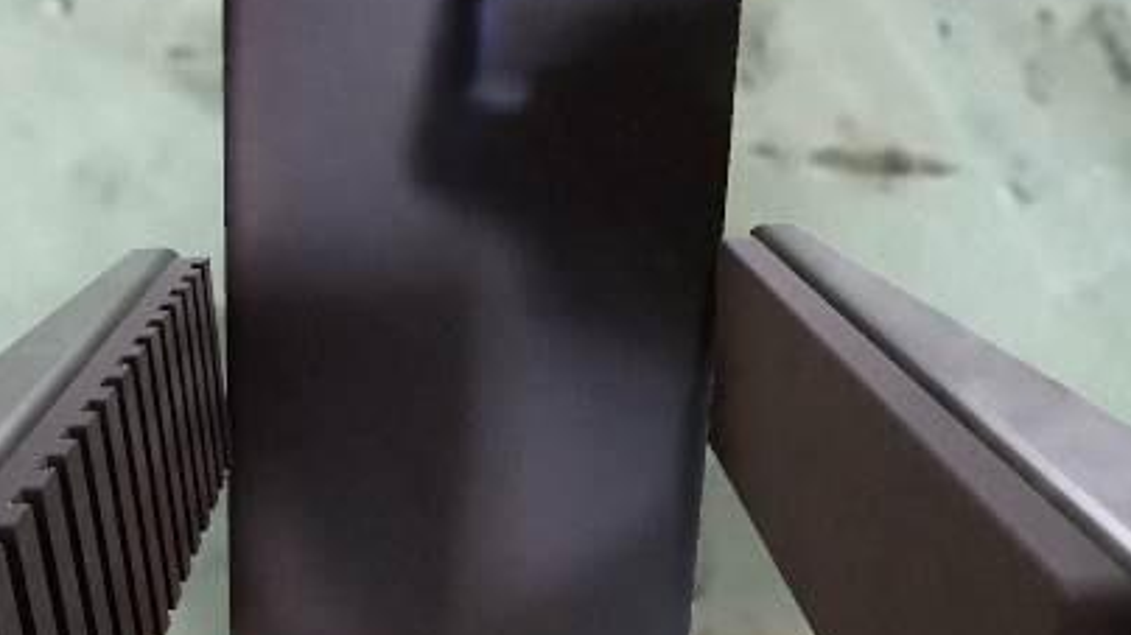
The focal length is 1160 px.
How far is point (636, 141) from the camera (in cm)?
10.7
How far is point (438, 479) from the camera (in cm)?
10.9
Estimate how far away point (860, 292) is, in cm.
8.3
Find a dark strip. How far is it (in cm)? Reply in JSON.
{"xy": [393, 527], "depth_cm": 11.0}
